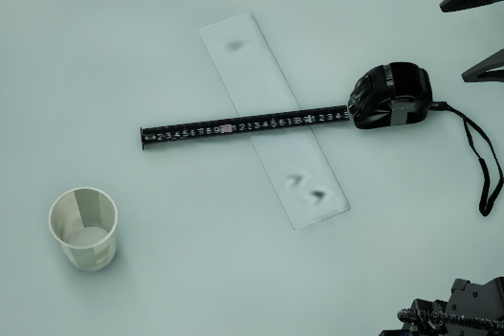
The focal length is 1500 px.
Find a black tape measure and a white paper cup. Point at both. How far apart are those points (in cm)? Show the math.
Black tape measure: at (383, 104), depth ≈ 170.9 cm
White paper cup: at (90, 225), depth ≈ 168.5 cm
Difference across the image ≈ 35.6 cm
Depth difference = 170.9 - 168.5 = 2.4 cm
Distance = sqrt(difference across the image^2 + depth difference^2) = sqrt(35.6^2 + 2.4^2) = 35.7 cm
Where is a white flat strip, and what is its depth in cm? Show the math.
Pixel: (291, 168)
Edges: (271, 184), (325, 158)
Size in pixels = sqrt((325 - 271)^2 + (184 - 158)^2) = 60 px
Actual size ≈ 7.1 cm
Depth = focal length * actual size / size in pixels = 1500 * 7.1 / 60 = 177.5 cm
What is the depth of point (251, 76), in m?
1.788
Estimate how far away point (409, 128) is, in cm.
175.8
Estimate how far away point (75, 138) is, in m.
1.747
